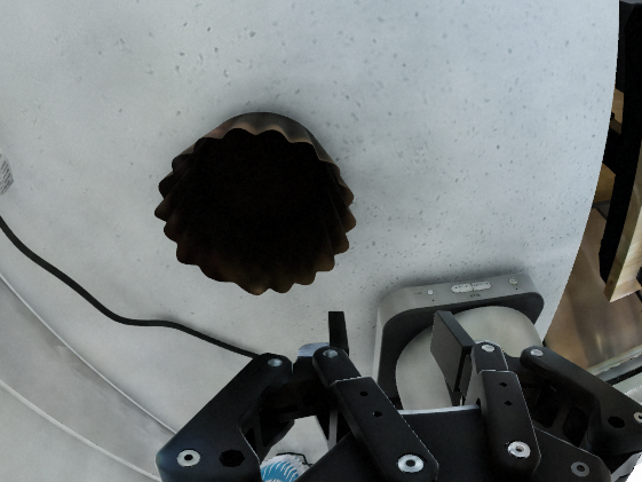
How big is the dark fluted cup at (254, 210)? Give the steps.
Physical span ≈ 12.5 cm
Edge pixels: (180, 262), (331, 158)
Span in the image = √((331 − 180)² + (262 − 158)²) = 183 px
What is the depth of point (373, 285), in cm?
33.8
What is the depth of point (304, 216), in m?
0.274
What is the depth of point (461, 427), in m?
0.082
